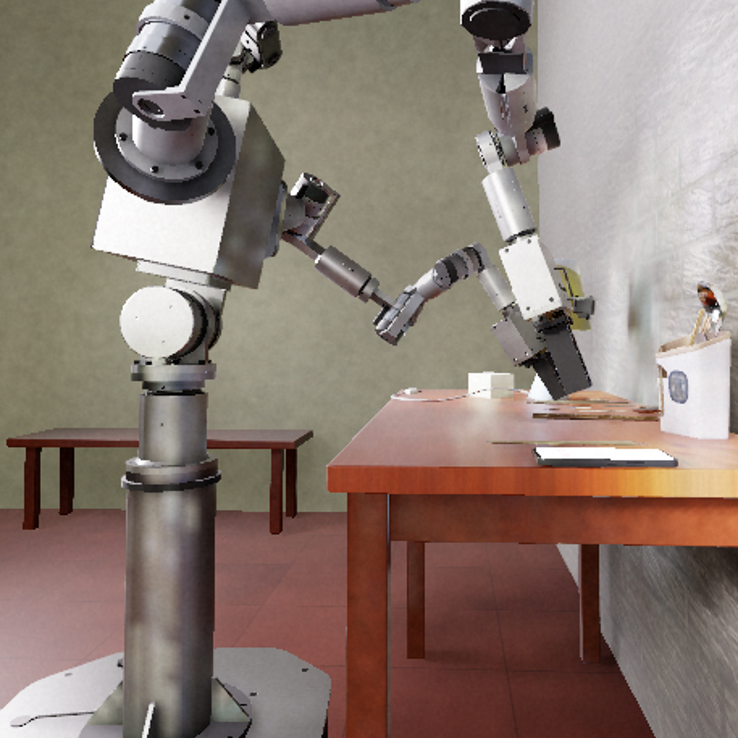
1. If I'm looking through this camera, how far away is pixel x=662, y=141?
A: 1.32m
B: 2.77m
A
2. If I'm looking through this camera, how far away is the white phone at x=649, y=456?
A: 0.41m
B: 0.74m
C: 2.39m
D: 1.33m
B
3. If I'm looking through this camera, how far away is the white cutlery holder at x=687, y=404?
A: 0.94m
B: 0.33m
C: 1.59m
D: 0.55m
A
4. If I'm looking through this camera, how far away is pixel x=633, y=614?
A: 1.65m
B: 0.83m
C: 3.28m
A
